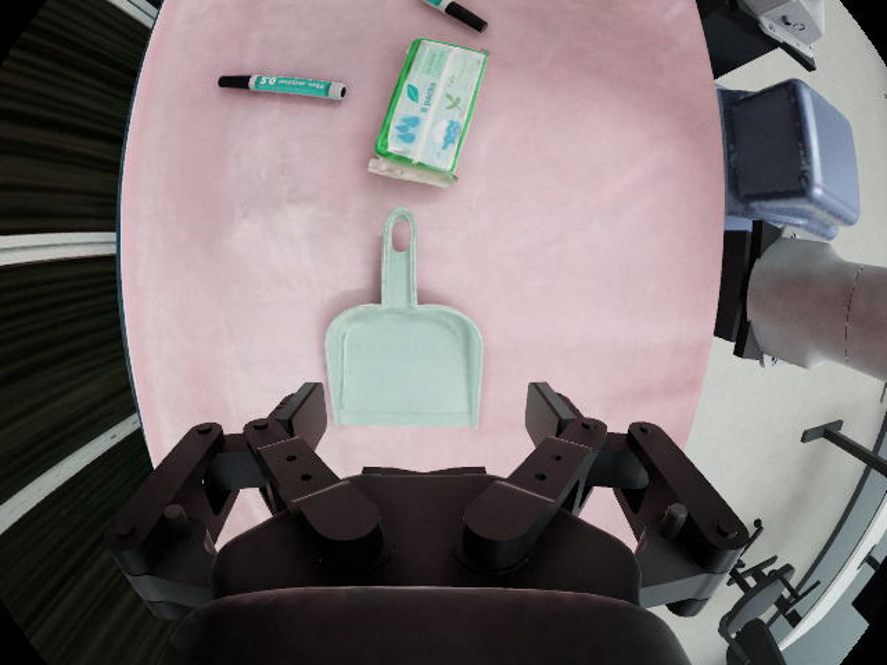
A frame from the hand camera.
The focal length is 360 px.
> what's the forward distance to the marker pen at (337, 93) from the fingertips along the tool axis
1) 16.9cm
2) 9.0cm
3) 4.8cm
1) 16.9cm
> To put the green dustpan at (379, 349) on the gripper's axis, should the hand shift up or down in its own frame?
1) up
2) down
2) down
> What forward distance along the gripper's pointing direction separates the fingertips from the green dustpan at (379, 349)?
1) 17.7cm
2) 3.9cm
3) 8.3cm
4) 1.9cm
1) 17.7cm
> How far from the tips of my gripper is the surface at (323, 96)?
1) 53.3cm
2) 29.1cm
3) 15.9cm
2) 29.1cm
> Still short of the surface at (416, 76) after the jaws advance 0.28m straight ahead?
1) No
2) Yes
1) No
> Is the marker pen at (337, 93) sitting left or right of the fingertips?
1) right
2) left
2) left
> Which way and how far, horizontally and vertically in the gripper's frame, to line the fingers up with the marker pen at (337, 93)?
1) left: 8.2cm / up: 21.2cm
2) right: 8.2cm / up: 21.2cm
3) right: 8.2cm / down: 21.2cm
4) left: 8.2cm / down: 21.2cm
1) left: 8.2cm / up: 21.2cm
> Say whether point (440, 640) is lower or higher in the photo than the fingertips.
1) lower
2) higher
1) lower
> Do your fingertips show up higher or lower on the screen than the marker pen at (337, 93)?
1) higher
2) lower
2) lower
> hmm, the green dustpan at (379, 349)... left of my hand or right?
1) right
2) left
2) left
